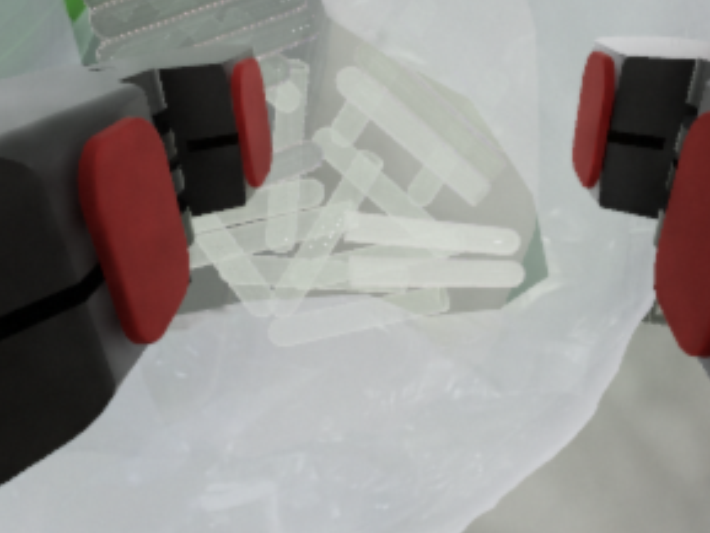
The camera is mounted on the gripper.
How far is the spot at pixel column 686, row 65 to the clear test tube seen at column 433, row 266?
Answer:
0.111 m
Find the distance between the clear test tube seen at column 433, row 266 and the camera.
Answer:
0.198 m
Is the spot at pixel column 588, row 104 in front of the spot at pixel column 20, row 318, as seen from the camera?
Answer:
Nope
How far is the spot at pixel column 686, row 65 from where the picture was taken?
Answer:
0.104 m
